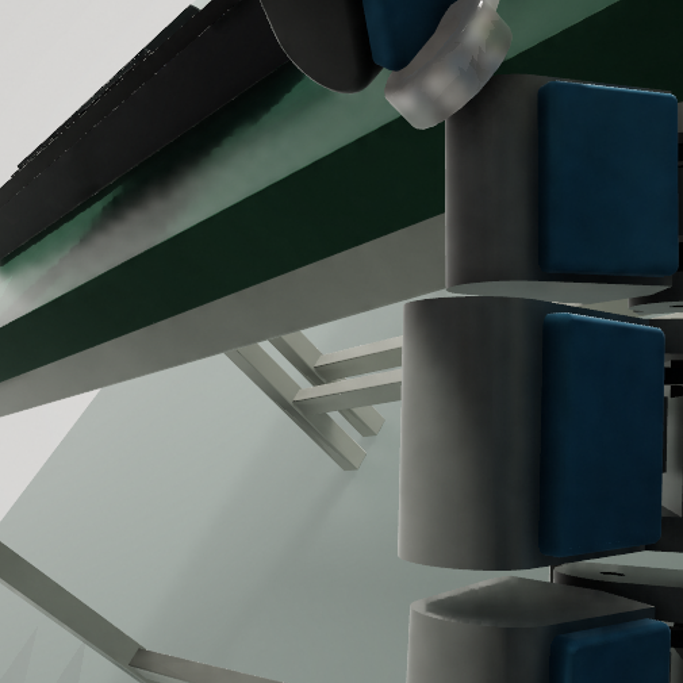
From the camera's point of view, is the point at (x=540, y=606) more than 5 cm away?
=> yes
Which is the more distant of the point at (x=598, y=292) and the long black bar at (x=187, y=88)?
=> the long black bar at (x=187, y=88)
What is the true 3D distance from the point at (x=651, y=391) to the long black bar at (x=187, y=88)?
=> 39.2 cm
is the point at (x=26, y=240) nearer to camera compared to the point at (x=626, y=540)
=> no
Give the depth of the point at (x=620, y=284) relative to the camera.
=> 11.1 cm
Estimate the distance that separates the point at (x=498, y=185) and the point at (x=626, y=540).
=> 4.4 cm
What's the depth of the point at (x=498, y=185) in this frame?
=> 10.7 cm
